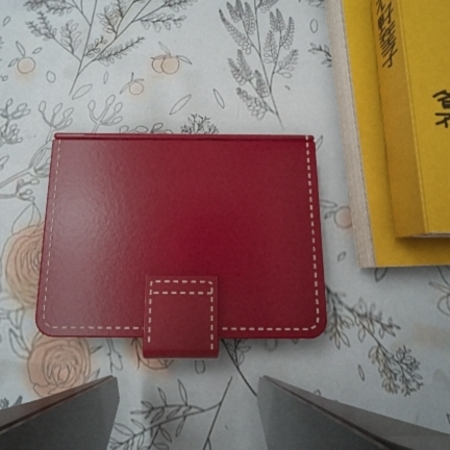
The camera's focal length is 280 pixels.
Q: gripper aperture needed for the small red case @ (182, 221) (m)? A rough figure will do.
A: ~0.10 metres
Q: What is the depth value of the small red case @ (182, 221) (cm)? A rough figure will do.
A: ~11 centimetres
